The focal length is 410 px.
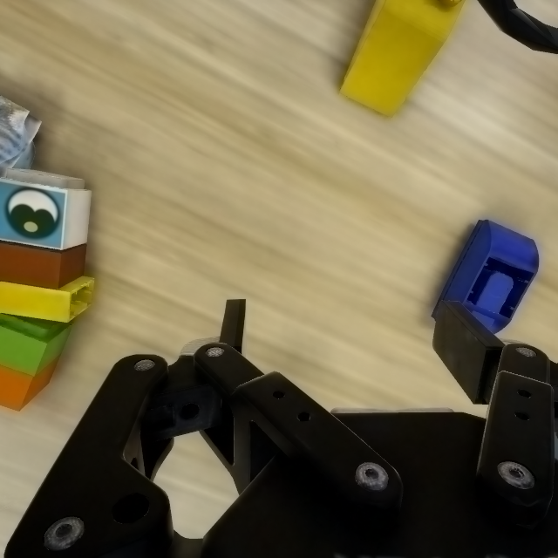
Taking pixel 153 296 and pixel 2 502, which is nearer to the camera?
pixel 153 296

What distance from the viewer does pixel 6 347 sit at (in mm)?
201

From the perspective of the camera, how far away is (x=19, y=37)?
0.664ft

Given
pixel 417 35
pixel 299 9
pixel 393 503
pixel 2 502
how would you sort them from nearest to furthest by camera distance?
pixel 393 503 → pixel 417 35 → pixel 299 9 → pixel 2 502

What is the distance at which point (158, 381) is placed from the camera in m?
0.10

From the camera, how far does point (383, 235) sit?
237 millimetres

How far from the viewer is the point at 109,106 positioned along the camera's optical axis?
21.2 centimetres

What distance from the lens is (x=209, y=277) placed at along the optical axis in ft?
0.77

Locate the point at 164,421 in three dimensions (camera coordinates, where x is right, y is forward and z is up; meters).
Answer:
(-0.031, 0.113, -0.039)

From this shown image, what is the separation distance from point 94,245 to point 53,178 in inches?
1.82

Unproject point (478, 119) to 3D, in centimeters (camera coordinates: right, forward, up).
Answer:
(11.0, 22.7, 8.8)

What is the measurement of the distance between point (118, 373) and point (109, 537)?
0.05 m

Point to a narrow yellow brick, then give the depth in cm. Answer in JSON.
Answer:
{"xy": [56, 305], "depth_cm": 19.9}

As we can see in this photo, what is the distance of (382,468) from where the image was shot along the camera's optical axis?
0.238ft

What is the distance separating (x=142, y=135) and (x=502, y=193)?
203 mm

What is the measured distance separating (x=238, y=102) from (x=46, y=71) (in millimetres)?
96

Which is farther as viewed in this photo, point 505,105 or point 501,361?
point 505,105

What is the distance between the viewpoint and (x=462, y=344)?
0.14 metres
